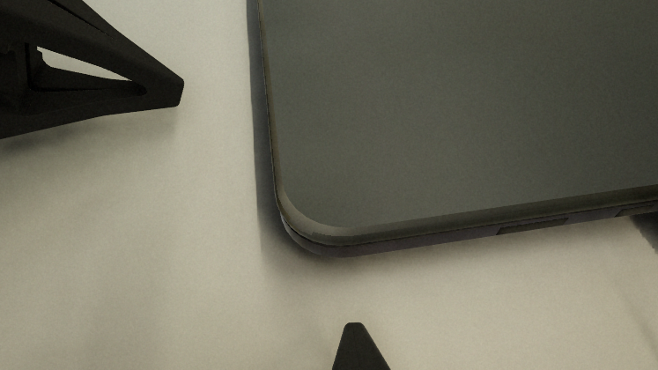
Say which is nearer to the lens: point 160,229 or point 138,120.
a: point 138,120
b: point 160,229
b

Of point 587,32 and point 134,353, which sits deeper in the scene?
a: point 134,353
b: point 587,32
b

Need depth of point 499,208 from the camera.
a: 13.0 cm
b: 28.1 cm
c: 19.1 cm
a

